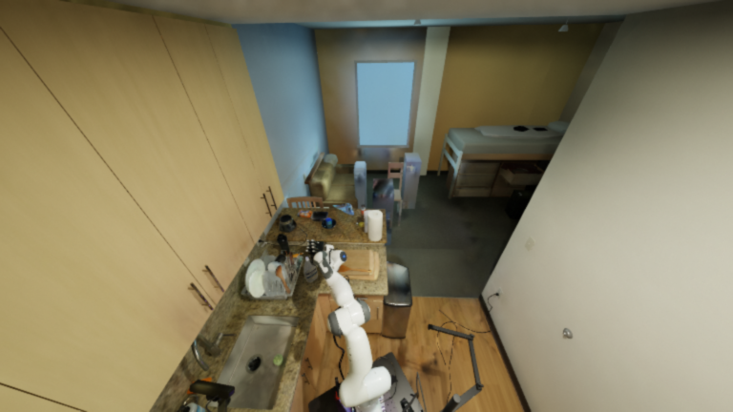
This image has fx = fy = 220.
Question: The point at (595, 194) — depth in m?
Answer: 1.23

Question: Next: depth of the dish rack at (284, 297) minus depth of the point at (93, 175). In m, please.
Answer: 1.07

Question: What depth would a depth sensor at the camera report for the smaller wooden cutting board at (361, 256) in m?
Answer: 2.01

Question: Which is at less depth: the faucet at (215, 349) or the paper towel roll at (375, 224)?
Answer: faucet

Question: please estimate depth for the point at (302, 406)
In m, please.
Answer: 1.49

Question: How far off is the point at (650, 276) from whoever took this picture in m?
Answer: 0.98

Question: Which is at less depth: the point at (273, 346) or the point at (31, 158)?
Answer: point at (31, 158)

